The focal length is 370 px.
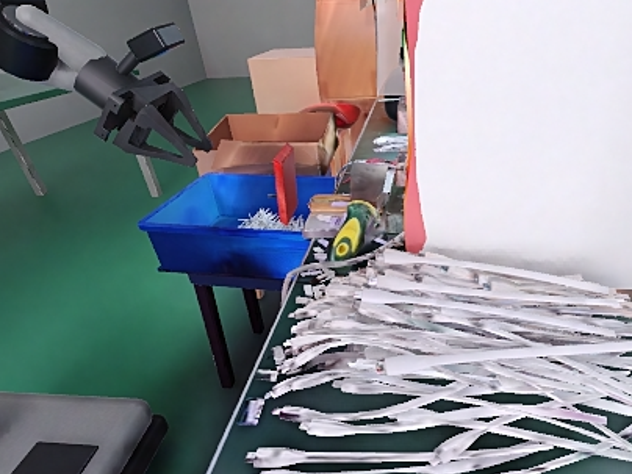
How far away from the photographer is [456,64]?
26.3cm

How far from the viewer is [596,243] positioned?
12.28 inches

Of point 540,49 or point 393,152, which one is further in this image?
point 393,152

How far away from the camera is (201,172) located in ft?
4.142

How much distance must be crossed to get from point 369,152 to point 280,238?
25.8 centimetres

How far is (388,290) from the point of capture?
11.48 inches

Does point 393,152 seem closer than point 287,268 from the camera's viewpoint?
Yes

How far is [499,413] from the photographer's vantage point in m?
0.233

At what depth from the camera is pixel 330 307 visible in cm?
33.0

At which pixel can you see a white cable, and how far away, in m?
[387,280], 0.293 m

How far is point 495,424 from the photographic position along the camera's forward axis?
0.228 metres

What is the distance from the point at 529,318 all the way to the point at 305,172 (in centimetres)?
91.2

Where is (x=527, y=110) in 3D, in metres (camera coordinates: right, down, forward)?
(0.169, -0.098, 0.268)

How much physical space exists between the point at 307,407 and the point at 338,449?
0.041m

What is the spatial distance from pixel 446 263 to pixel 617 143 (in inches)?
6.53

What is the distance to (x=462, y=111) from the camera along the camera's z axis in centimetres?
27.8

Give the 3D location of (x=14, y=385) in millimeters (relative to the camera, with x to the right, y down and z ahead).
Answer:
(-942, 486, 1374)
